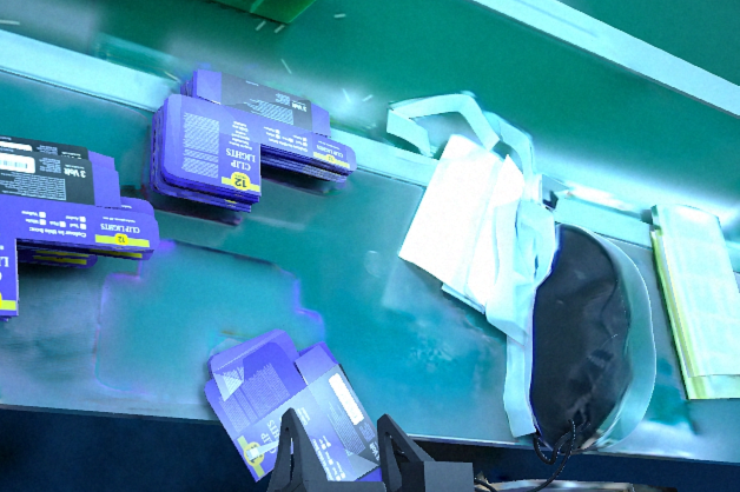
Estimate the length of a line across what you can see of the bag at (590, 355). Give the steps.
Actual size ≈ 26.6 cm
Edge pixels: (590, 230), (590, 450)
Size in pixels = 450 − 230 = 220 px
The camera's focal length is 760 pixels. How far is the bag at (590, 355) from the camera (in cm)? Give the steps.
Distance = focal length × actual size / size in pixels = 760 × 26.6 / 220 = 91.9 cm
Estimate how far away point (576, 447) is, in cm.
83.2
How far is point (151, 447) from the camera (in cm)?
140.1
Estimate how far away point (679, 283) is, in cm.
107.3
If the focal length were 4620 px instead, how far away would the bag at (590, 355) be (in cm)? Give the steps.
Distance = focal length × actual size / size in pixels = 4620 × 26.6 / 220 = 558.6 cm
